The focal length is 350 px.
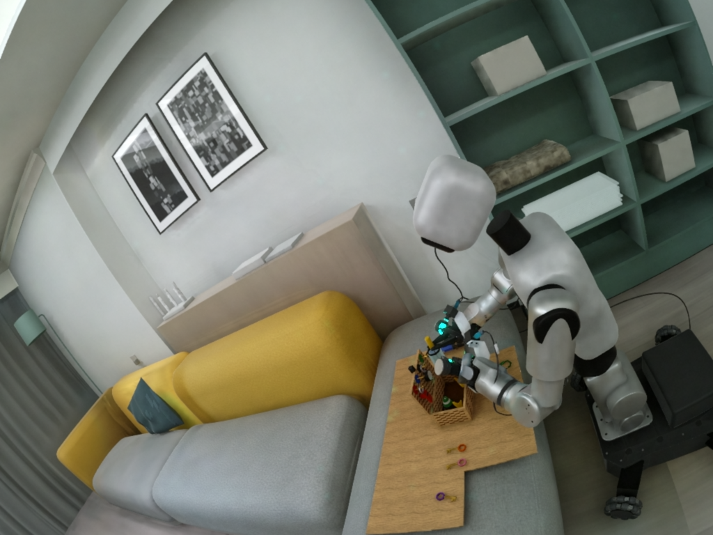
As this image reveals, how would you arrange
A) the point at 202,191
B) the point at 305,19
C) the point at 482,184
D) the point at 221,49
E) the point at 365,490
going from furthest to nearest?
the point at 202,191, the point at 221,49, the point at 305,19, the point at 365,490, the point at 482,184

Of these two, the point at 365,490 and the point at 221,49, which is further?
the point at 221,49

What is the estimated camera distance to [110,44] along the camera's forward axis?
115.6cm

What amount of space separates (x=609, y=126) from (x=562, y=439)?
1198mm

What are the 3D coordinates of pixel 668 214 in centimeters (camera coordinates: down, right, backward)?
(-26.6, 155.6, -121.8)

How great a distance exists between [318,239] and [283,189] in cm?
38.9

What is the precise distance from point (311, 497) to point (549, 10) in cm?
195.8

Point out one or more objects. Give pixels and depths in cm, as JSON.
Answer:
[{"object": "blanket", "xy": [543, 158], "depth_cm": 114.6}, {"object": "box", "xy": [519, 55], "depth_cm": 99.6}]

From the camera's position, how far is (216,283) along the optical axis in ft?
6.64

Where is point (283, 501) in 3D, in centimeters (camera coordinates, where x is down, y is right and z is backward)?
(77.9, -24.5, -95.4)

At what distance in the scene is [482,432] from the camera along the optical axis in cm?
78.2

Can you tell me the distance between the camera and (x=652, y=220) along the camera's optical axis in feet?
4.16

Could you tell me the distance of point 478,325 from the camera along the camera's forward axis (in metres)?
1.00

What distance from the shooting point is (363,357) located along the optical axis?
1.38 meters

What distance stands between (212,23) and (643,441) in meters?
2.35

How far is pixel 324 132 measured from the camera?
1.49 metres

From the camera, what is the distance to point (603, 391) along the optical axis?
0.68 m

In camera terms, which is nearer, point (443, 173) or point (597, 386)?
point (443, 173)
